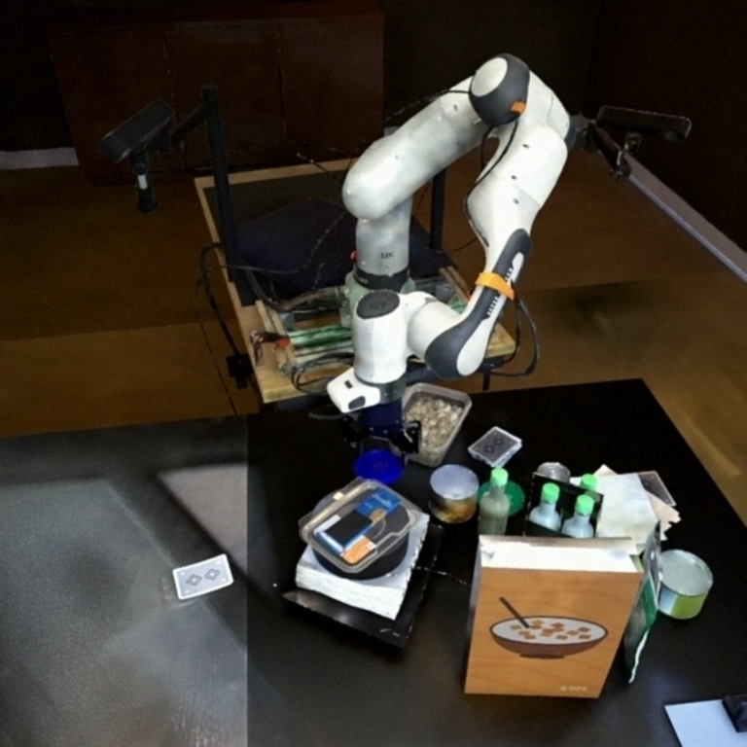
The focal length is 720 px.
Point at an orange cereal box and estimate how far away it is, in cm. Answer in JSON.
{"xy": [551, 628], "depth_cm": 92.9}
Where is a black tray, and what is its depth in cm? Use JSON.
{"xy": [338, 613], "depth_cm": 110.1}
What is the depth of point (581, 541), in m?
0.885
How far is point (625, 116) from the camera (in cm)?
138.2
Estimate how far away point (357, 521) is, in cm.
110.2
